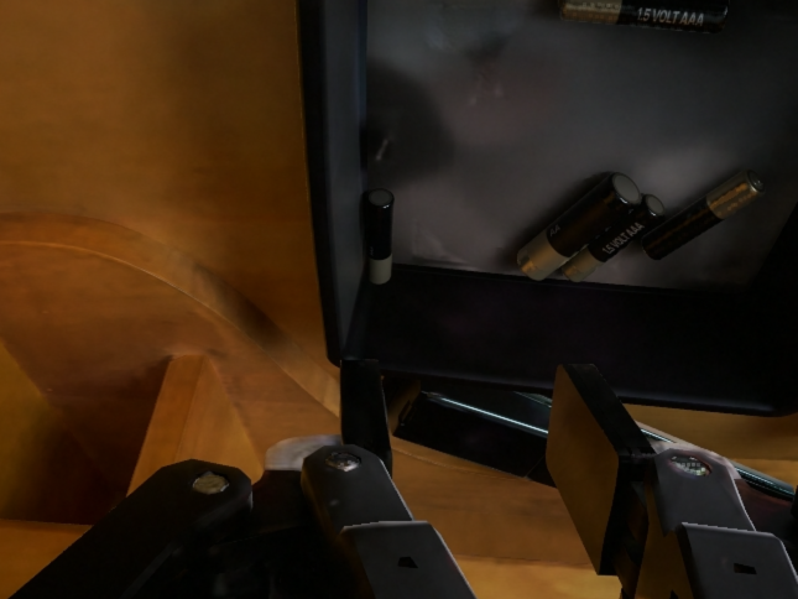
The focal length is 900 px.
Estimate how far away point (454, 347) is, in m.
0.336
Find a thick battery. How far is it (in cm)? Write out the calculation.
Location: (564, 238)
Edge pixels: (522, 271), (634, 182)
Apparent span = √((634 − 522)² + (271 − 182)²) = 143 px
True span ≈ 5.0 cm
Distance = focal length × true span / apparent span = 900 × 5.0 / 143 = 31.5 cm
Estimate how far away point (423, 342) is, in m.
0.338
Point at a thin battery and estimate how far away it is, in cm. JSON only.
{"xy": [375, 230], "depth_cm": 32.5}
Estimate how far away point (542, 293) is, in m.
0.345
